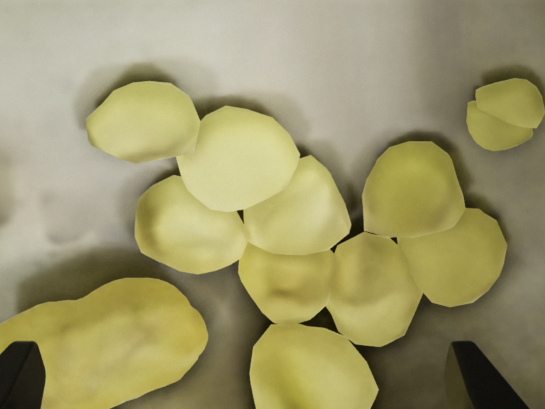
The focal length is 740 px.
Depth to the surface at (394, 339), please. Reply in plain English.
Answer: Relative to the camera, the surface at (394, 339) sits at a depth of 0.248 m.
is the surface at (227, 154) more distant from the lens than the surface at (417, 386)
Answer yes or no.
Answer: No.
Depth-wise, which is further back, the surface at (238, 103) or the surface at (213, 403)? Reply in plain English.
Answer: When the surface at (238, 103) and the surface at (213, 403) are compared by camera distance, the farther is the surface at (213, 403).
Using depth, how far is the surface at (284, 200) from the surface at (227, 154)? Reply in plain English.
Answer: As the crow flies, the surface at (284, 200) to the surface at (227, 154) is 0.023 m.
